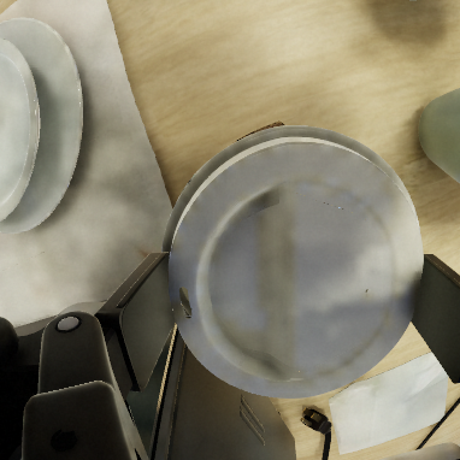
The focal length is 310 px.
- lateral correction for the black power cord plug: right
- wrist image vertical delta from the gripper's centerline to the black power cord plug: 23 cm down
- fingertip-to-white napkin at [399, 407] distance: 32 cm
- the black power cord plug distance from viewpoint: 28 cm
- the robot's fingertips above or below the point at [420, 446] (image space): above
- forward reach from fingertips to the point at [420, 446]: 14 cm
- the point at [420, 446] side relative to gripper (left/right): right
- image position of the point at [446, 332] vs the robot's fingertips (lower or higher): lower
